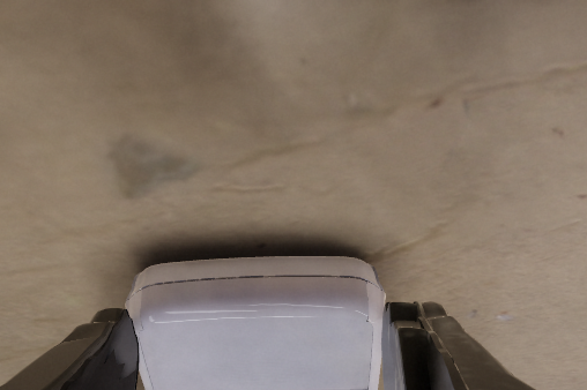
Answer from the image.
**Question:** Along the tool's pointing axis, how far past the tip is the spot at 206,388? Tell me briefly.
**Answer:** That'd be 32 millimeters.

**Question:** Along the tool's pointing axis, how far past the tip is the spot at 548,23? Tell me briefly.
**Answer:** That'd be 46 millimeters.

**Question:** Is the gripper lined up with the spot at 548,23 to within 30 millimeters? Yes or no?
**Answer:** No

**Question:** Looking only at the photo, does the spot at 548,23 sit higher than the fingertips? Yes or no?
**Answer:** Yes.

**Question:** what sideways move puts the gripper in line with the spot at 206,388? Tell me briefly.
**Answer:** 15 millimeters left to line up with the spot at 206,388.

